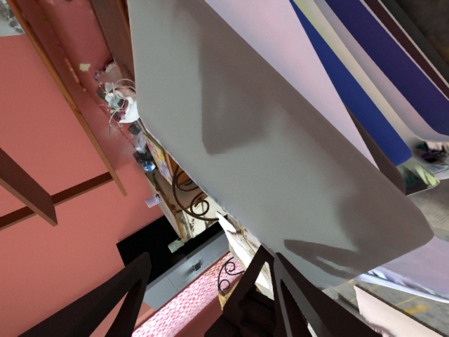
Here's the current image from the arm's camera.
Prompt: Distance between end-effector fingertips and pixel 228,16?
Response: approximately 0.138 m

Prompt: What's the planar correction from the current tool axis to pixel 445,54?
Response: 0.234 m right and 0.141 m up

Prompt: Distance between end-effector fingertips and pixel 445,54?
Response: approximately 0.301 m

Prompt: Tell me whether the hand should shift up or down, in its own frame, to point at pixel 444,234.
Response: down

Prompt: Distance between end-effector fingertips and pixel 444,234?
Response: approximately 0.340 m

